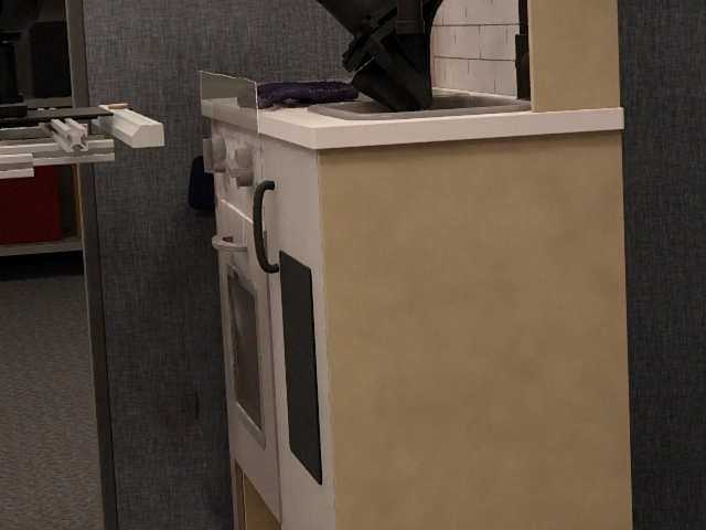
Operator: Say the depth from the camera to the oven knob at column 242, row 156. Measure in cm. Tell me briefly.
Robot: Roughly 190 centimetres from the viewpoint.
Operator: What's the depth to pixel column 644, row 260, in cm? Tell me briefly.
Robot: 242 centimetres from the camera.
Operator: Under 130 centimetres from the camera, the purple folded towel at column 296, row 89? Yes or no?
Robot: no
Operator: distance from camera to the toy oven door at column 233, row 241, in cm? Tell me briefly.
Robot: About 205 centimetres from the camera.
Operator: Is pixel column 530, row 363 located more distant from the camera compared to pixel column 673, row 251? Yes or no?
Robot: no
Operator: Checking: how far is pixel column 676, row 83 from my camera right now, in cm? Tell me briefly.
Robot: Approximately 240 centimetres.
